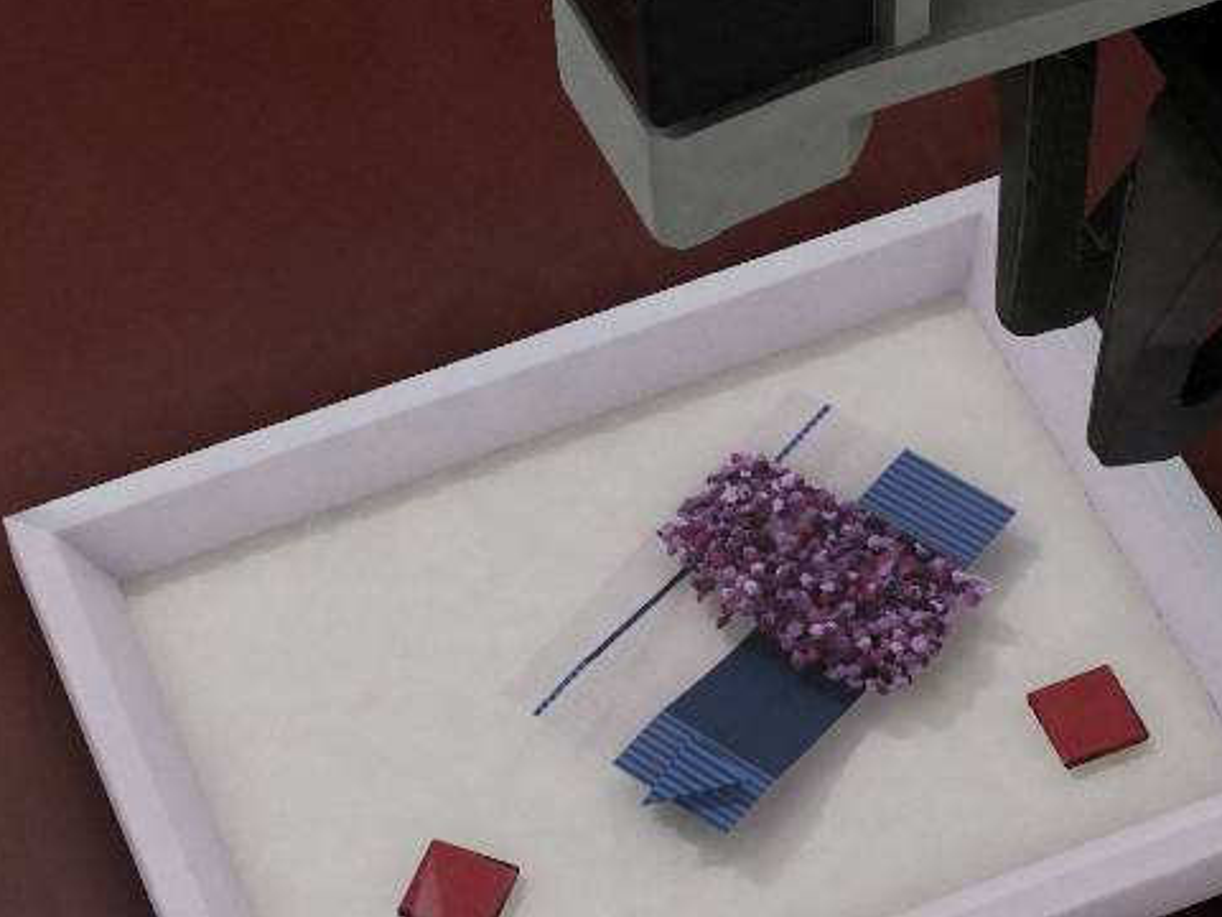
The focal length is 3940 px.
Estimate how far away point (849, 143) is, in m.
0.46
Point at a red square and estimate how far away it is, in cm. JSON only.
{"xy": [1075, 706], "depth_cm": 62.7}
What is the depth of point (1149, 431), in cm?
54.0
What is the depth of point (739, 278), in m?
0.67
